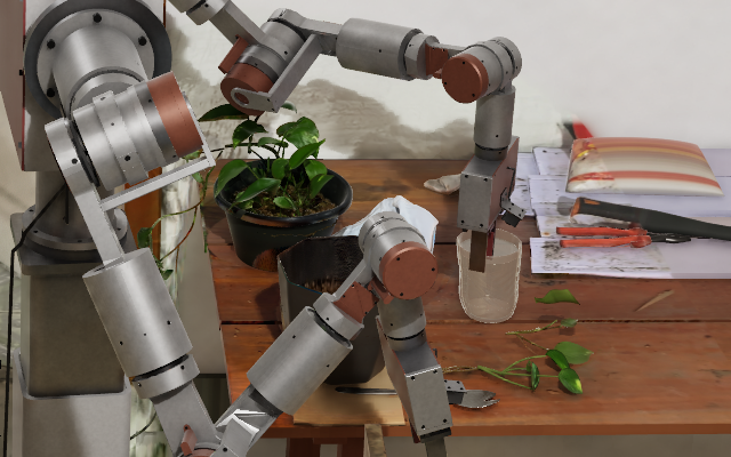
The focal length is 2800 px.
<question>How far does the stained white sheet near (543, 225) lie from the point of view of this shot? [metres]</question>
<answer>4.24m.</answer>
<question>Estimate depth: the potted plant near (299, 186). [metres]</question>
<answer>4.10m.</answer>
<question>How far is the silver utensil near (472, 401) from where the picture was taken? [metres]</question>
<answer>3.76m.</answer>
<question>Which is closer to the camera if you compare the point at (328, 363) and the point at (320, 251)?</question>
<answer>The point at (328, 363).</answer>
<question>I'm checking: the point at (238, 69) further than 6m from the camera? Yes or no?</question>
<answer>No.</answer>
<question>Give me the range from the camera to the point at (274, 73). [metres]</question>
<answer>3.86m.</answer>
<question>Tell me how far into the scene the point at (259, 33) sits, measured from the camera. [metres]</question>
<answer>3.87m.</answer>
